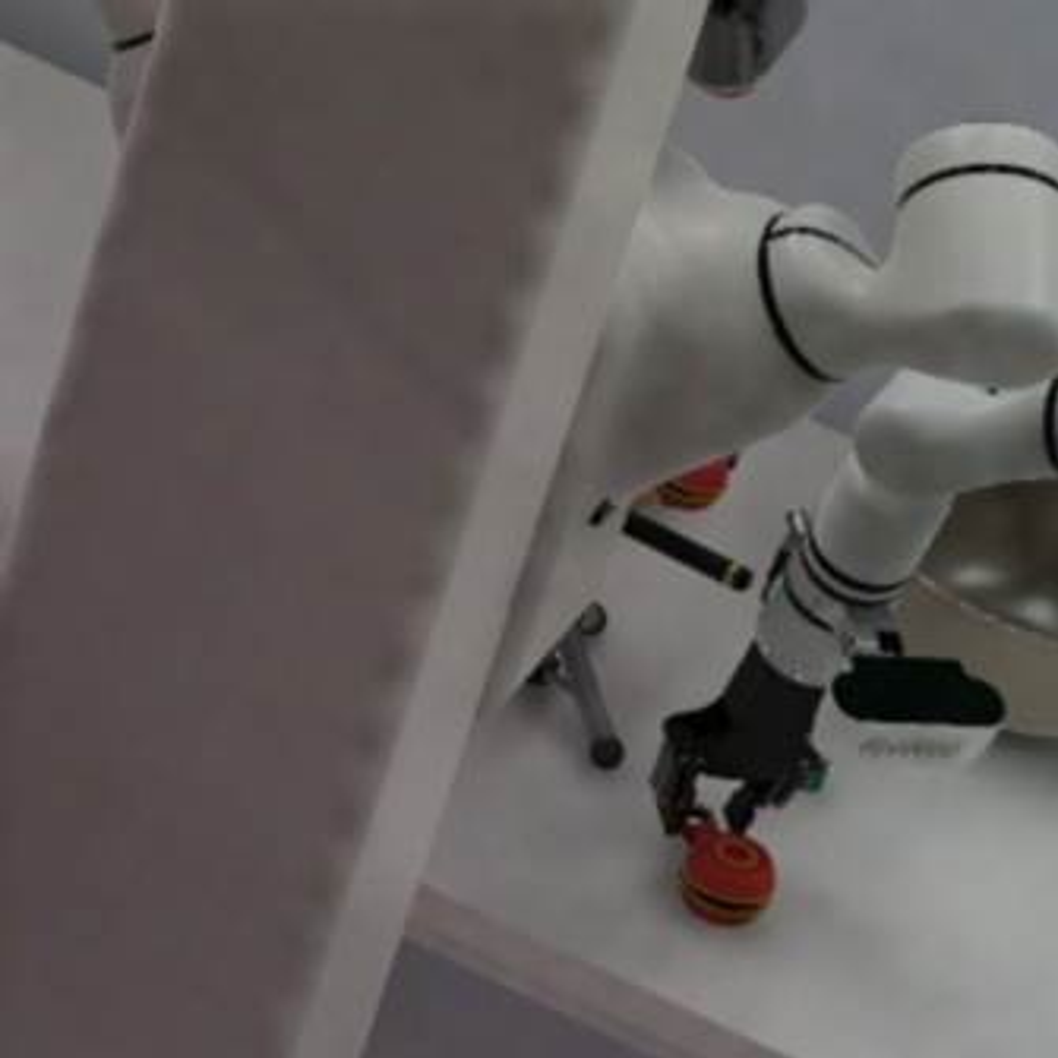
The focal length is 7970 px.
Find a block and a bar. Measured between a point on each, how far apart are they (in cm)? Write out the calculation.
Block: at (709, 879), depth ≈ 411.9 cm
Bar: at (721, 566), depth ≈ 418.7 cm
Gap across the image ≈ 16.3 cm
Depth gap = 418.7 − 411.9 = 6.8 cm
Total distance = √(gap across the image² + depth gap²) = √(16.3² + 6.8²) = 17.7 cm
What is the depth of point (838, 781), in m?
4.289
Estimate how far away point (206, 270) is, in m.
3.493
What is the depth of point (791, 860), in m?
4.210
